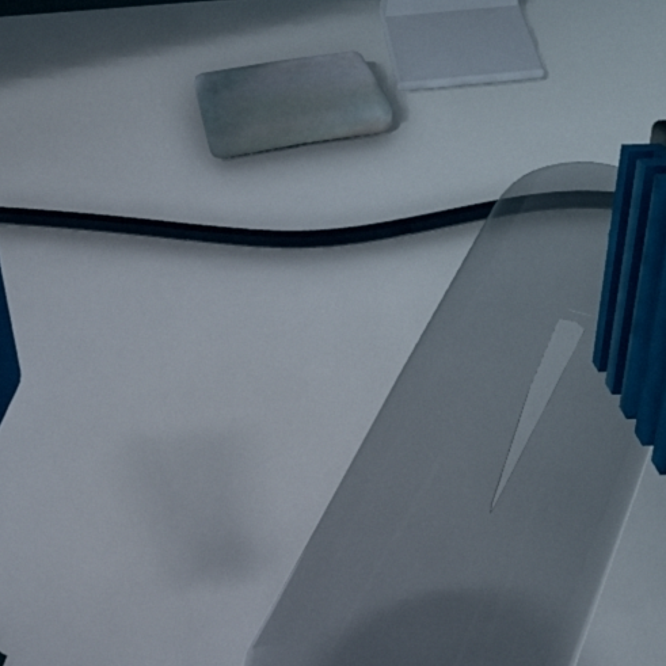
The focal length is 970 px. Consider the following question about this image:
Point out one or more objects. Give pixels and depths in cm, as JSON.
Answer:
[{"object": "long black cable", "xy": [307, 242], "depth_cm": 31.2}, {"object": "grey rounded slab", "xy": [240, 114], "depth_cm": 33.6}]

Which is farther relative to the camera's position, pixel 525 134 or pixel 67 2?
pixel 67 2

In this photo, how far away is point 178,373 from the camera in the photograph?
0.943 feet

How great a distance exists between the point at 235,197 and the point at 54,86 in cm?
9.2

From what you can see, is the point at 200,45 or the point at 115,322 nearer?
the point at 115,322

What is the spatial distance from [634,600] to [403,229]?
0.441ft

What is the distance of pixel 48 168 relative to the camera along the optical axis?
1.115ft

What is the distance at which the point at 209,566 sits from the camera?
0.821ft

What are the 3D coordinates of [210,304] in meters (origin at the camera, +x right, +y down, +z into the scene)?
(-0.038, -0.009, 0.303)

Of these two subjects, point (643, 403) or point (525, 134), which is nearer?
point (643, 403)

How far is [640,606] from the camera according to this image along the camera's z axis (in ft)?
0.798

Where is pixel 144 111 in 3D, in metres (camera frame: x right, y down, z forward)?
(-0.069, -0.080, 0.358)

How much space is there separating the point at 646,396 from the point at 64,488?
21.6cm

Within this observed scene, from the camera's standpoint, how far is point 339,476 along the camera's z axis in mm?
266

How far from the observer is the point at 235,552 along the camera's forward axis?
0.253 meters

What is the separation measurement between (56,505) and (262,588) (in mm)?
62

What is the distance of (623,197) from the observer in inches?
3.13

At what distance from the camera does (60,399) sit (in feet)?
0.925
